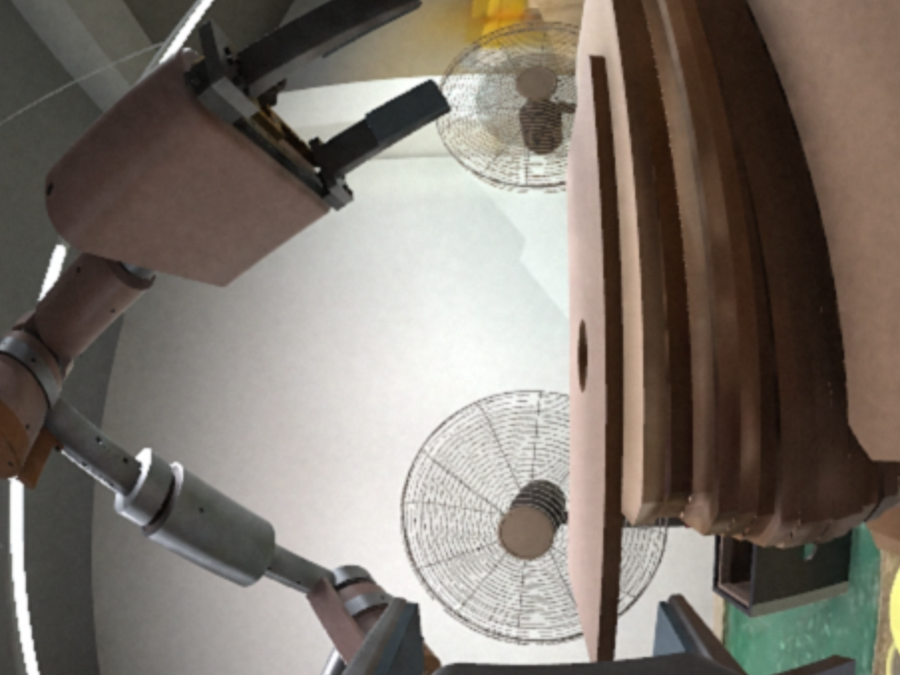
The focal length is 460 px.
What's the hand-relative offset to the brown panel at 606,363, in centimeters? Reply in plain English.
1.7 cm to the right, 7.1 cm up and 1.1 cm forward in the gripper frame.
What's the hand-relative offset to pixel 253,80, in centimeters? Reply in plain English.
10.4 cm to the left, 17.2 cm up and 2.6 cm forward in the gripper frame.
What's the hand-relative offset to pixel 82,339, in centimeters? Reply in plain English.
25.2 cm to the left, 7.4 cm up and 7.4 cm forward in the gripper frame.
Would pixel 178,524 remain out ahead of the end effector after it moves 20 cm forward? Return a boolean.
False
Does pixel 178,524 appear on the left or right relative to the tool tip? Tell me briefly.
That's left.
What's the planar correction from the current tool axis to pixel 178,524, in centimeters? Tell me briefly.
You'd move 22.2 cm to the left and 4.1 cm down.
